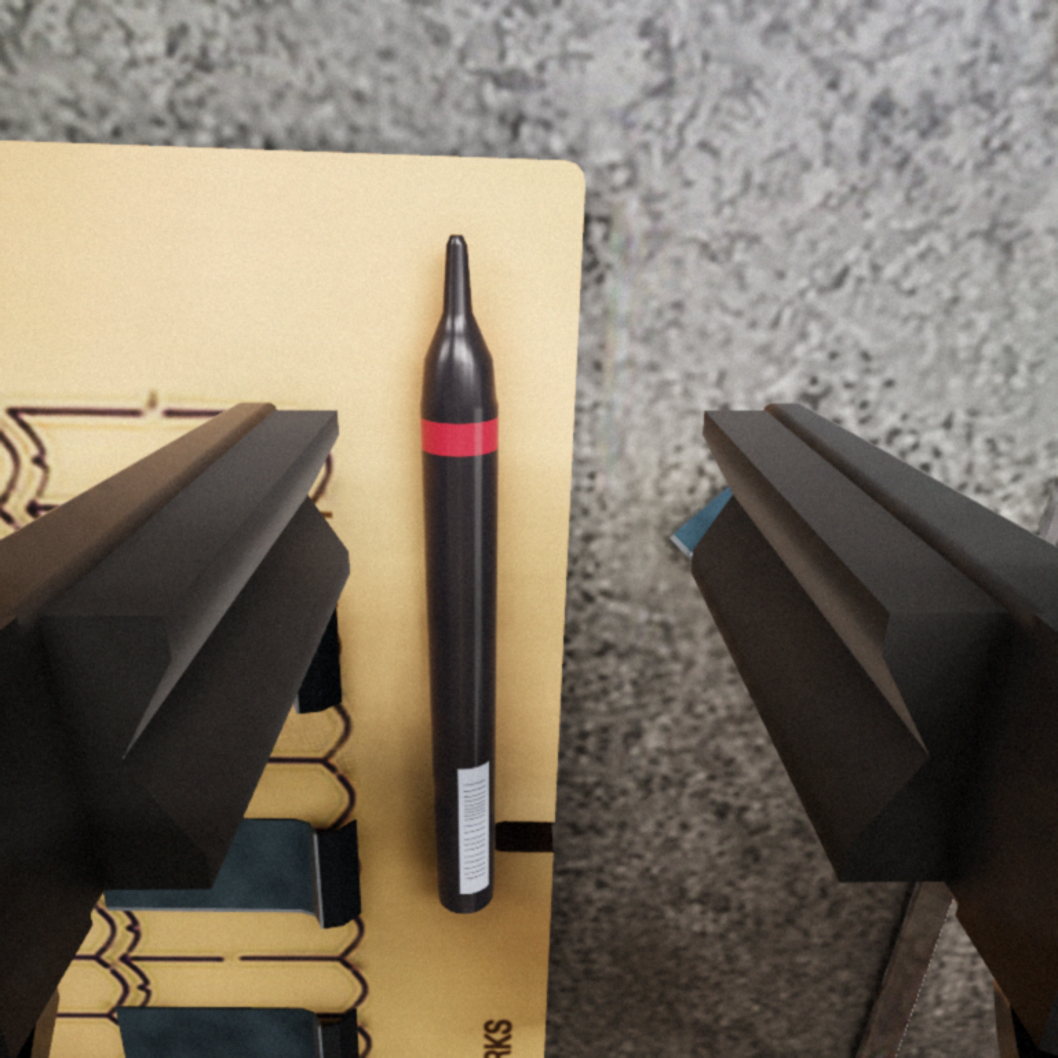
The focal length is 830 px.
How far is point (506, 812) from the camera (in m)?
0.17
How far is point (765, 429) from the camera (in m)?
0.09
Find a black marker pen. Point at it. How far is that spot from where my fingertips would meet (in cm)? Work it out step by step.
Where the fingertips would meet: at (521, 489), depth ≈ 10.6 cm
Black marker pen: at (467, 723), depth ≈ 14.5 cm
Ahead = object depth − fingertip depth = 14.5 − 10.6 = 3.9 cm
Right of the fingertips ≈ -1.0 cm
Down from the fingertips ≈ 3.9 cm
Total distance = √(ahead² + right² + down²) = √(3.9² + (-1.0)² + 3.9²) = 5.6 cm
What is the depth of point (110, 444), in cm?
13.8
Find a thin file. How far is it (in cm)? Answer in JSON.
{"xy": [912, 940], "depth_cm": 20.0}
